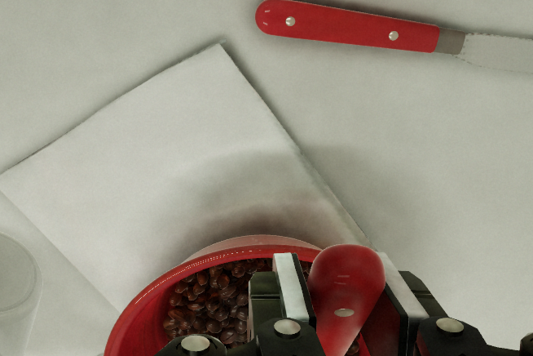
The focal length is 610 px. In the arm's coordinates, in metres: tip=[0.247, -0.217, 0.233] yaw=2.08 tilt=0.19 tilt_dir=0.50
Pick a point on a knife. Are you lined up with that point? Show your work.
Knife: at (473, 46)
Spot straight below the gripper: (276, 98)
Offset right in the picture ≈ 0.093 m
Offset up in the picture ≈ 0.028 m
Picture right, in the arm's axes = (cos(yaw), sin(yaw)) = (cos(2.08), sin(2.08)) = (-0.487, 0.873)
Picture up, in the arm's axes = (-sin(yaw), cos(yaw)) = (-0.873, -0.487)
Move = offset right × picture right + offset up × picture up = 0.093 × (-0.487, 0.873) + 0.028 × (-0.873, -0.487) = (-0.070, 0.068) m
Target = tip + move = (0.247, -0.217) + (-0.070, 0.068) = (0.177, -0.149) m
Length of the move = √((-0.070)² + 0.068²) = 0.098 m
Lined up (within 0.02 m)? 0.098 ≥ 0.02, so no
